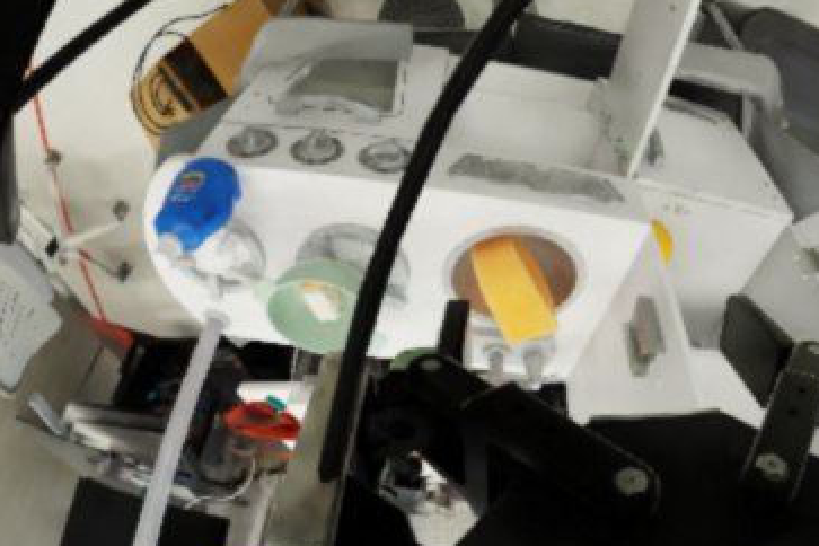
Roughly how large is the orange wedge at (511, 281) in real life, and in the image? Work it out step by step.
Real span: about 11.8 cm
Opposite edges: (493, 236), (534, 338)
Apparent span = sqrt((534 - 493)^2 + (338 - 236)^2) = 110 px
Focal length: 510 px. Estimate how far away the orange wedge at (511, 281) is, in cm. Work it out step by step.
Depth = focal length * real span / apparent span = 510 * 11.8 / 110 = 54.7 cm
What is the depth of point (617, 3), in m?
1.116
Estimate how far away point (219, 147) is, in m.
0.478
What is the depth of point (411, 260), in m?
0.552
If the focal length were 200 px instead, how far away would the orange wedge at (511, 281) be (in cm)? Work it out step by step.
Depth = focal length * real span / apparent span = 200 * 11.8 / 110 = 21.5 cm
